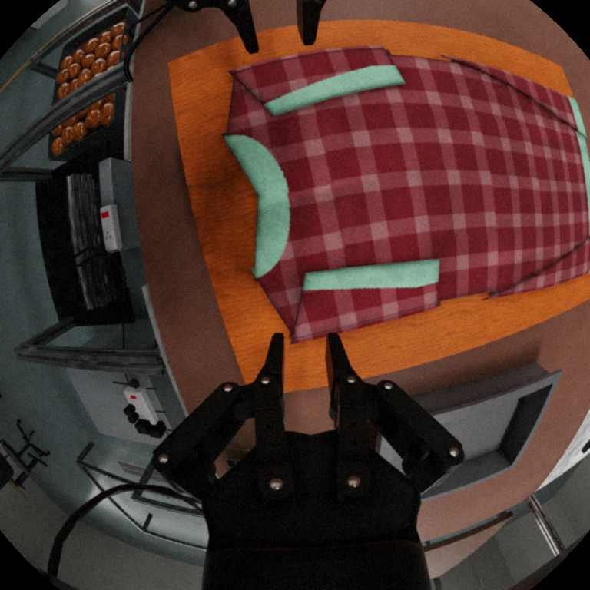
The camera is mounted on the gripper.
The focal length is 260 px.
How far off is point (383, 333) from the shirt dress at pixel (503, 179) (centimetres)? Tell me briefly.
~20.1 centimetres

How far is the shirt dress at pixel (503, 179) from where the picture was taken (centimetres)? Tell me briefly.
Roughly 18.1 centimetres from the viewpoint.

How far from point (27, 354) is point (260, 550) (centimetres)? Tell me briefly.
~91.0 centimetres

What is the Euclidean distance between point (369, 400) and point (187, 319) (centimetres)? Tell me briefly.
Approximately 29.0 centimetres.

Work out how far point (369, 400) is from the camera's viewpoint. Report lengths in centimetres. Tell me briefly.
Looks like 11.9 centimetres.

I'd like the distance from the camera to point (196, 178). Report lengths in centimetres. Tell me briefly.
Roughly 19.8 centimetres.

